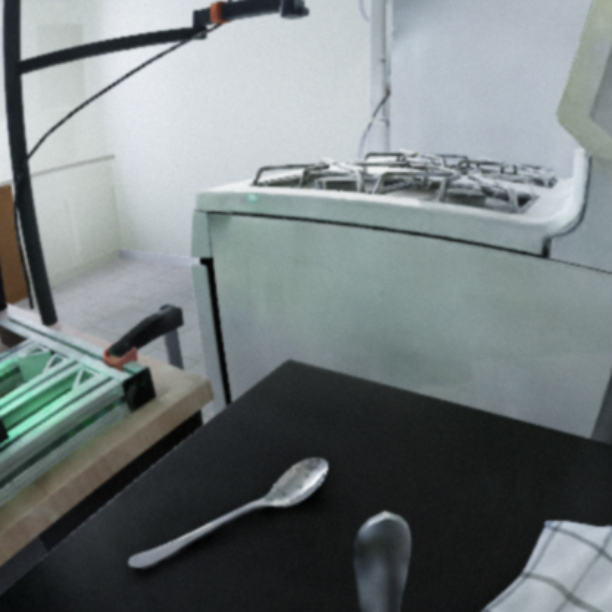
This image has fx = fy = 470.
Input: Figure out the depth difference between the burner grate at (x=497, y=186) and the closer pixel (x=480, y=425)
[1] 15 cm
[2] 10 cm
[3] 30 cm
[4] 21 cm
Output: 1
Input: How far does the spoon at (x=283, y=495) lie from the point of view of this shot?
[1] 17 cm
[2] 35 cm
Output: 2
Input: What's the camera's distance to pixel (x=602, y=508)?
[1] 62 cm
[2] 30 cm
Output: 2
Input: How much distance separates the camera from pixel (x=18, y=205)?
[1] 110 cm
[2] 190 cm
[3] 64 cm
Output: 3
Input: Who's farther from the camera here, pixel (x=430, y=584) or pixel (x=193, y=255)?
[1] pixel (x=193, y=255)
[2] pixel (x=430, y=584)
Output: 1
Input: For this image, determine the depth of pixel (x=556, y=506).
[1] 52 cm
[2] 31 cm
Output: 2
Input: Q: distance between the burner grate at (x=497, y=186) and pixel (x=556, y=506)?
[1] 20 cm
[2] 29 cm
[3] 41 cm
Output: 3
Input: How far is pixel (x=203, y=598) from me, looking through this camera?
[1] 6 cm
[2] 10 cm
[3] 16 cm
[4] 26 cm
Output: 4
